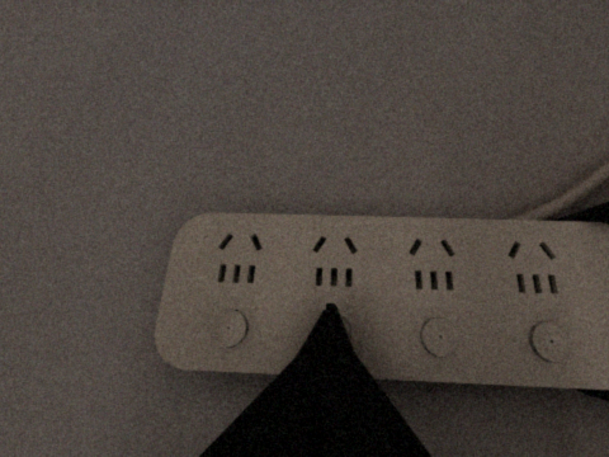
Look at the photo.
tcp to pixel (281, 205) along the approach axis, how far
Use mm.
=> 76 mm
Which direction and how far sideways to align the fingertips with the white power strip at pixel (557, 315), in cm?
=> 9 cm to the right
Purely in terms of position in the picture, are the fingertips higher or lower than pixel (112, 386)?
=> higher
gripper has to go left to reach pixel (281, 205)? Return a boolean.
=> true
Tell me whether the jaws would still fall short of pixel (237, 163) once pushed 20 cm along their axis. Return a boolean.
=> false
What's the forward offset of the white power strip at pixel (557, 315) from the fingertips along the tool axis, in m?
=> 0.01 m
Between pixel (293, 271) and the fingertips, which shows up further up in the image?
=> pixel (293, 271)
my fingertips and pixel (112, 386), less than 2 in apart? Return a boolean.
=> false
